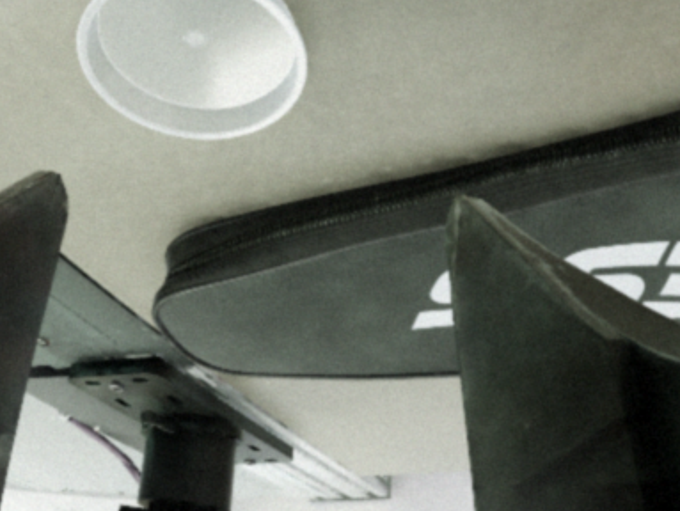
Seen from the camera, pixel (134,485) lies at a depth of 74.3 cm.
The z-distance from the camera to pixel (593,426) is 8.4 cm.
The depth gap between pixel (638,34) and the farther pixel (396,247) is 7.2 cm.
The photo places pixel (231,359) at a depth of 31.8 cm.
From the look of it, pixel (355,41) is 19.1 cm from the camera.
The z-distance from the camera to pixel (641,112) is 21.3 cm.
